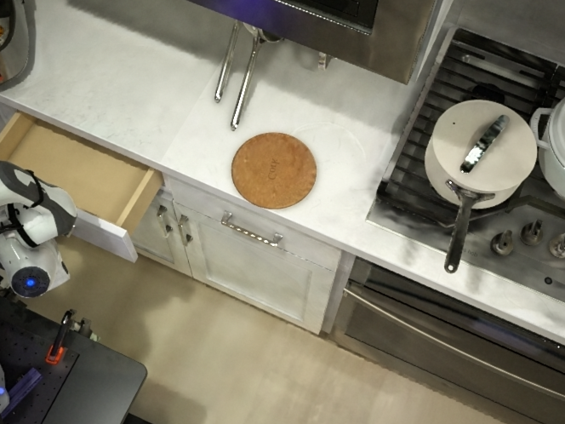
Could you estimate how far the round cork trivet @ (x=258, y=171) is from the camera? In m, please. Round it. Leave out the unit. Answer: 1.5
Between the oven door @ (x=370, y=316) and pixel (x=140, y=157), which is at greater depth? Answer: oven door @ (x=370, y=316)
The hob grate @ (x=431, y=78): less than 3 metres from camera? (yes/no) Answer: Yes
Is pixel (x=487, y=419) less than 1 metre away from where the picture was taken? (yes/no) Answer: No
Pixel (x=457, y=344) is how far from the camera? In m, please. Round it. Leave out the unit. Answer: 1.7
i need the depth for the cream lidded pot @ (x=447, y=182)
In m, please. Round it. Leave out the unit. Answer: 1.4
